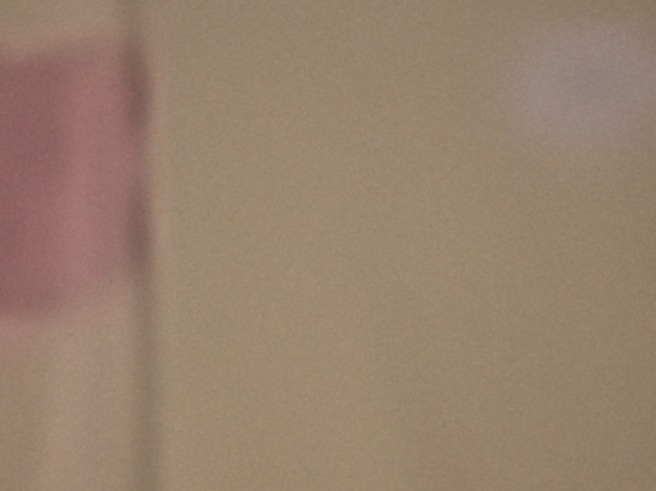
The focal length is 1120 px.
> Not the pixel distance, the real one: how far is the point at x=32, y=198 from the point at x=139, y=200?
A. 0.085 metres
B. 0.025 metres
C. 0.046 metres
B
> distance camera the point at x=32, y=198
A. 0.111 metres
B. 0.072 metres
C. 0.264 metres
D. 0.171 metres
C
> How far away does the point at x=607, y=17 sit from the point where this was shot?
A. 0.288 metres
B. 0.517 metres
A
